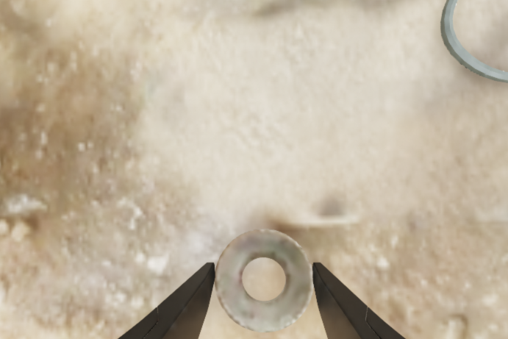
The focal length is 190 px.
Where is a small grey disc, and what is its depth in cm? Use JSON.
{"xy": [226, 268], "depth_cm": 10.7}
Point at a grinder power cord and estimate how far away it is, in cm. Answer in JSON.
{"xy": [453, 46], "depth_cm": 11.7}
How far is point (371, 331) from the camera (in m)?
0.062
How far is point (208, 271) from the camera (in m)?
0.095
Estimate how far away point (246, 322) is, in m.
0.105
